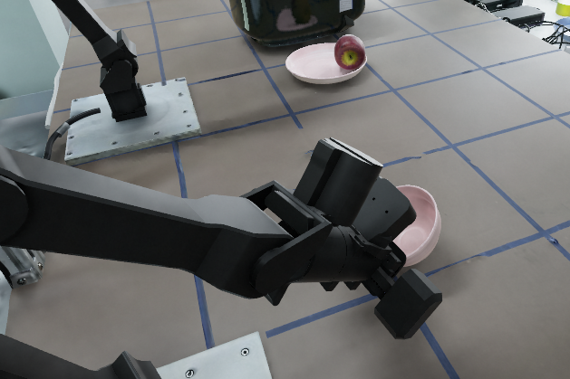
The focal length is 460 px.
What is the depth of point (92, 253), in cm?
24.8
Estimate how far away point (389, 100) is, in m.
1.000
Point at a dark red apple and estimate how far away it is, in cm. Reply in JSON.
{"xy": [350, 46], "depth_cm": 105.7}
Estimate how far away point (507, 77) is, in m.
1.063
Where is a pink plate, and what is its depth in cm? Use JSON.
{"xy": [320, 67], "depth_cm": 113.0}
